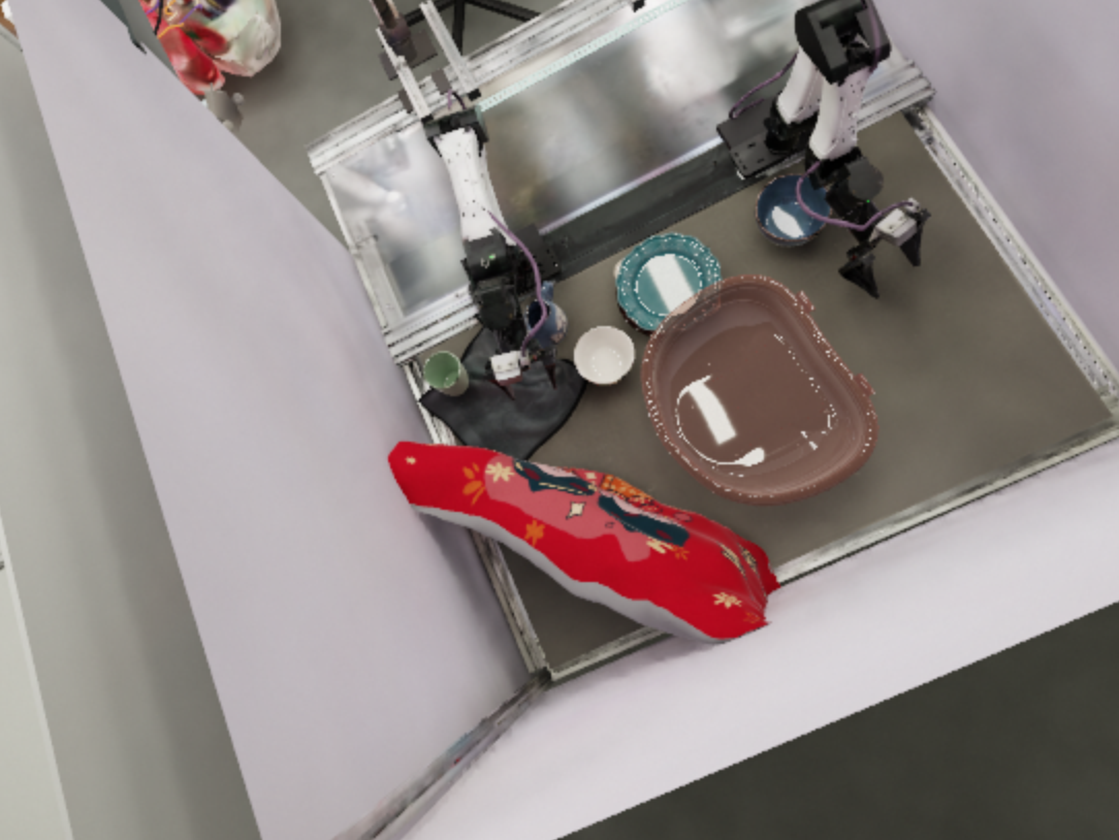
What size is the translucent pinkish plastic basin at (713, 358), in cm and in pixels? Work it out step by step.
Physical size ≈ 42.3 cm
Opposite edges: (685, 301), (822, 493)
Size in the image = √((822 - 685)² + (493 - 301)²) = 236 px
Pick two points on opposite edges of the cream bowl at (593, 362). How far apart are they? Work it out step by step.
Physical size ≈ 12.0 cm
Opposite edges: (573, 356), (633, 356)
Size in the image = 633 - 573 = 60 px
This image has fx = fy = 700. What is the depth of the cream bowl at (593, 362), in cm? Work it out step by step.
Depth = focal length × physical size / size in the image = 700 × 12.0 / 60 = 140.0 cm
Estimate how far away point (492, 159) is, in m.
1.587
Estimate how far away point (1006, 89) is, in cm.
123.7
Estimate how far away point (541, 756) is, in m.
0.743
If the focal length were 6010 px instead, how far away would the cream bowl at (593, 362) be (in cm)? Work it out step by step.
Depth = focal length × physical size / size in the image = 6010 × 12.0 / 60 = 1202.0 cm
